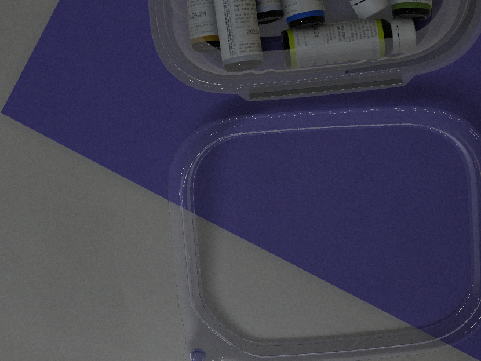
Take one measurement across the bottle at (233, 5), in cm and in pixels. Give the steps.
True span ≈ 2.4 cm
Edges: (215, 8), (255, 3)
Span in pixels = √((255 − 215)² + (8 − 3)²) = 40 px
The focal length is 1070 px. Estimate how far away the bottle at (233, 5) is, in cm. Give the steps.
Depth = focal length × true span ÷ span in pixels = 1070 × 2.4 ÷ 40 = 64.2 cm
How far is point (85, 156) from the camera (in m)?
0.664
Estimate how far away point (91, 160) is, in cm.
66.5
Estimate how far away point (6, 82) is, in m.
0.672
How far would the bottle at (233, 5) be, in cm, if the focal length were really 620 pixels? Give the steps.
Depth = focal length × true span ÷ span in pixels = 620 × 2.4 ÷ 40 = 37.2 cm
